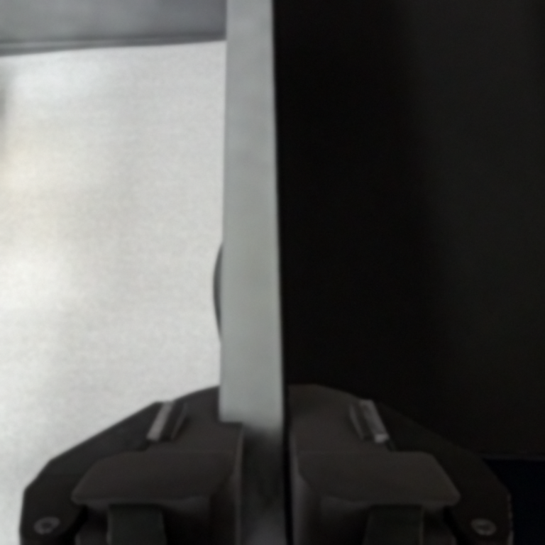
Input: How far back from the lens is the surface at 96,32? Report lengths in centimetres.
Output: 33.4 centimetres.
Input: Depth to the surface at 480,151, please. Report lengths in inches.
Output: 12.4 inches.
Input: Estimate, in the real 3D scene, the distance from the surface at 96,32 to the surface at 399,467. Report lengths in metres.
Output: 0.314 metres.
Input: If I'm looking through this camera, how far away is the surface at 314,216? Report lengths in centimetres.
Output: 29.7 centimetres.
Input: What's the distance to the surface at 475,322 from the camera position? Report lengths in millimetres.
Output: 272 millimetres.
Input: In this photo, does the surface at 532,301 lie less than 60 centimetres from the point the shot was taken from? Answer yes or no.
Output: Yes.
